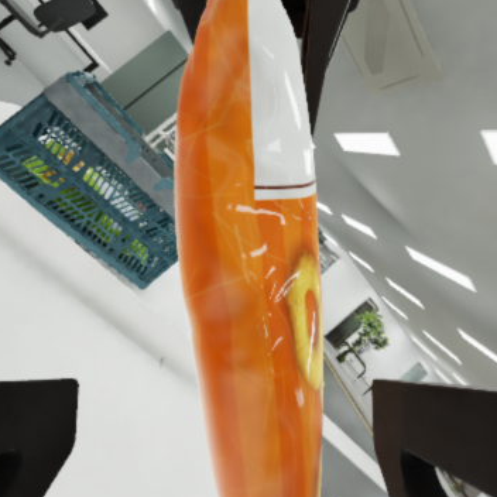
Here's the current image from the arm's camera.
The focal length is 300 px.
What is the depth gap between the gripper fingertips and the dark teal basket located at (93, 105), along the approach direction only in cm?
=> Approximately 30.1 centimeters.
How should the TCP move, along its own three axes, to reach pixel (307, 284) in cm?
=> Go 2.0 centimeters right, 2.5 centimeters up and 1.5 centimeters forward.
what's the side-to-side gap from the fingers to the dark teal basket
(in cm)
=> Probably 21.7 centimeters left.
